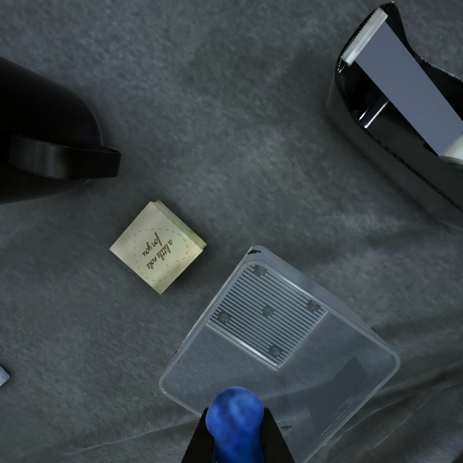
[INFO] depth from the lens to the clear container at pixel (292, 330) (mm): 232
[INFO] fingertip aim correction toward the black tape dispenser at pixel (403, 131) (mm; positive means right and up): 93, 84
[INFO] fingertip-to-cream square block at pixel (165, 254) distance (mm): 126
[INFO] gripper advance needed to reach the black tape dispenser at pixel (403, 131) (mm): 102
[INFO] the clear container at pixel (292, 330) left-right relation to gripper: right
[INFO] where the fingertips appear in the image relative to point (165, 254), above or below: below
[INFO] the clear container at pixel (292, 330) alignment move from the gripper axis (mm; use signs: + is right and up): 48, -69
